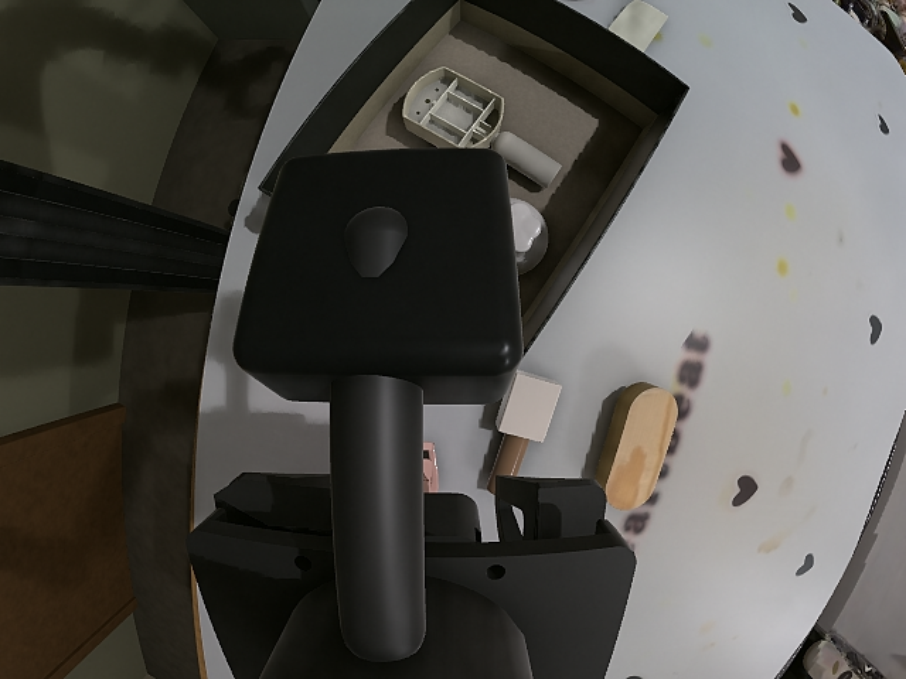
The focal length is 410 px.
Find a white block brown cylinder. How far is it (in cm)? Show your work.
Pixel: (537, 402)
Endpoints: (517, 437), (537, 376)
Apparent size = sqrt((537 - 517)**2 + (437 - 376)**2) = 64 px
Physical size ~ 3.9 cm
Depth = focal length * physical size / apparent size = 410 * 3.9 / 64 = 25.0 cm
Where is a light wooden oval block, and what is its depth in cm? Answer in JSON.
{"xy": [639, 456], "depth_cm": 24.4}
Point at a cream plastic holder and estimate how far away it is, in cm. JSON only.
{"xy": [460, 118], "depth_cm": 24.0}
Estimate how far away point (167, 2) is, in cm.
67.0
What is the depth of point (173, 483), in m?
1.054
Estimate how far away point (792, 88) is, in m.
0.242
